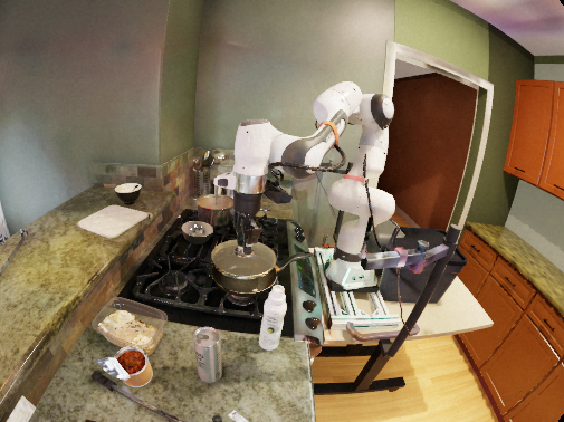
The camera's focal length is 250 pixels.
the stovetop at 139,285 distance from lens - 693 mm
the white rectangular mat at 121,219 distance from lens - 764 mm
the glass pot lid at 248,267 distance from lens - 669 mm
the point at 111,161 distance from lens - 1007 mm
